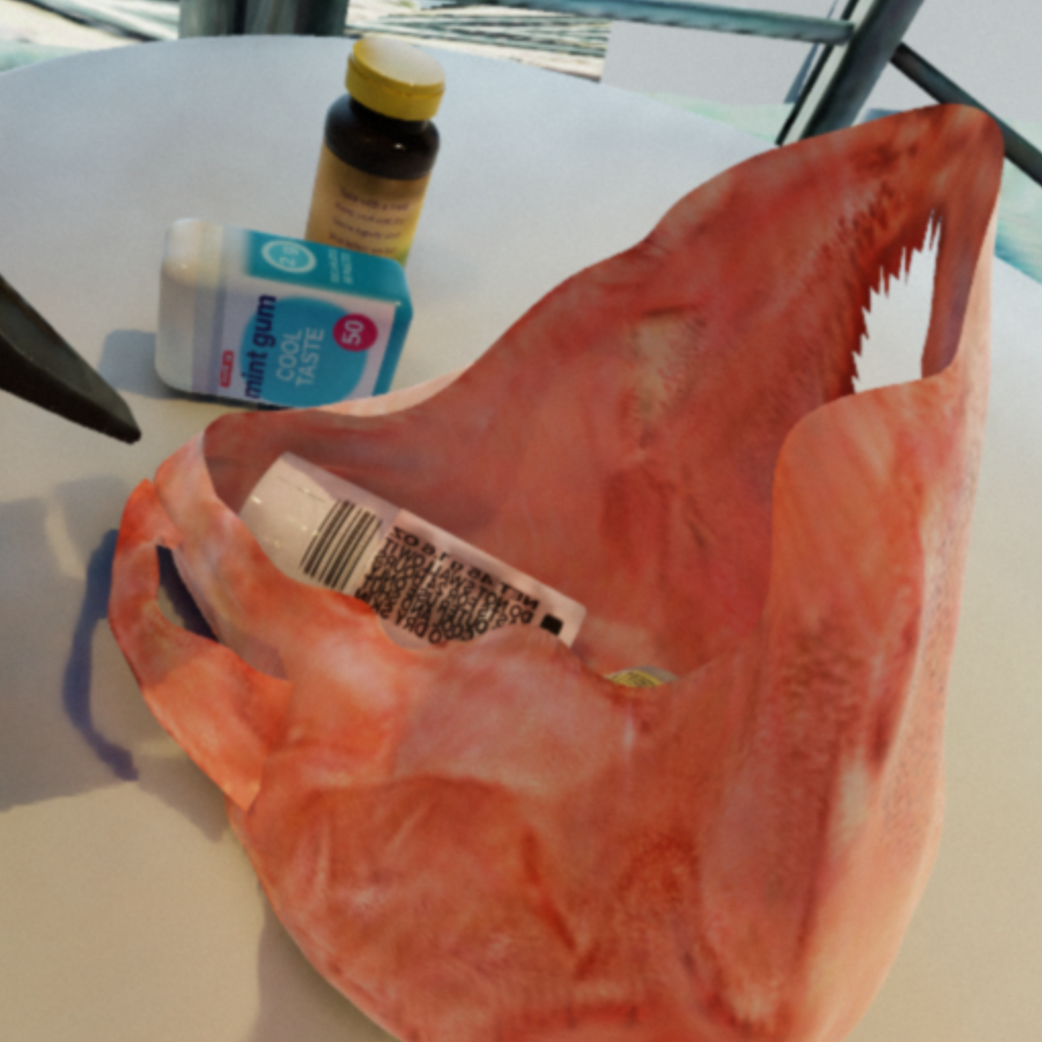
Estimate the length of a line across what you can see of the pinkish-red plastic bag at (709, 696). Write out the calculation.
Actual size ≈ 20.9 cm
Opposite edges: (523, 313), (864, 1012)
Apparent size = √((864 − 523)² + (1012 − 313)²) = 778 px
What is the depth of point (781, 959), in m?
0.18
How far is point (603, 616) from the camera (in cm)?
37.4
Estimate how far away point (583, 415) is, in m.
0.33
